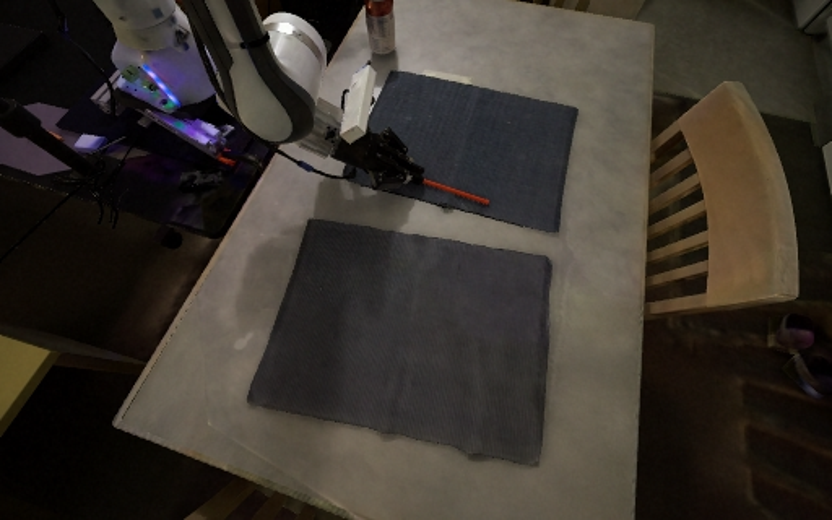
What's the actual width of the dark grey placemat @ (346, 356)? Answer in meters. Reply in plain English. 0.445 m, roughly.
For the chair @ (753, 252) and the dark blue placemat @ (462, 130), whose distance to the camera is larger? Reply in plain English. The dark blue placemat.
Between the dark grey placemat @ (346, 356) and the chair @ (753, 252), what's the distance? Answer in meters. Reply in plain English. Close to 0.637 m.
